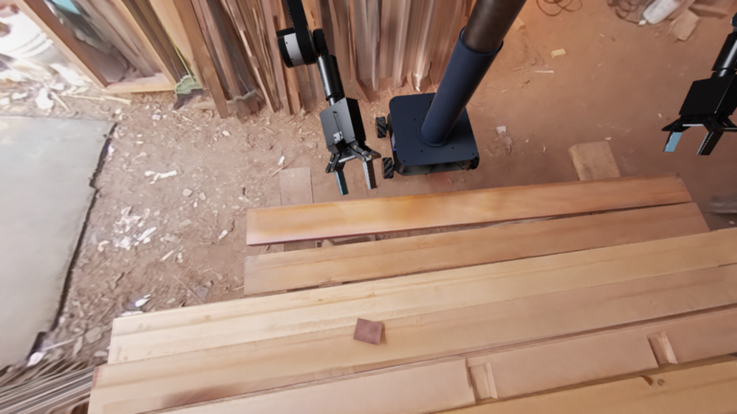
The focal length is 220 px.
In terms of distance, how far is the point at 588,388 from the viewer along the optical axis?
0.561 metres

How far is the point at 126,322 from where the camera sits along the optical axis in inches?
21.10

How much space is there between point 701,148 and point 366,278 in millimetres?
1017

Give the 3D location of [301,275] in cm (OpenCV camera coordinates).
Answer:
(-17.7, 18.0, 58.7)

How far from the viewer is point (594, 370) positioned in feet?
1.878

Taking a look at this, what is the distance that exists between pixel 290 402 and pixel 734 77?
1.377 m

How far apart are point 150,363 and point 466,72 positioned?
127.9 centimetres

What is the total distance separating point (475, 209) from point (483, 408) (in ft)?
1.628

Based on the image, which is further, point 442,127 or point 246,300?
point 442,127

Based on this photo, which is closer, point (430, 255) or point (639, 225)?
point (430, 255)

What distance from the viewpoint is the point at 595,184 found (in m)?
0.711

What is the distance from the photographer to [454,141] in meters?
1.330

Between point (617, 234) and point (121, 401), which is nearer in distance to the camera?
point (121, 401)

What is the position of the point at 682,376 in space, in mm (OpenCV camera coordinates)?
(819, 442, 582)

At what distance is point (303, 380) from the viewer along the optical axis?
528 millimetres

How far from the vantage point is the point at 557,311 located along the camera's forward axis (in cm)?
60.4

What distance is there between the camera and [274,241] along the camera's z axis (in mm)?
605
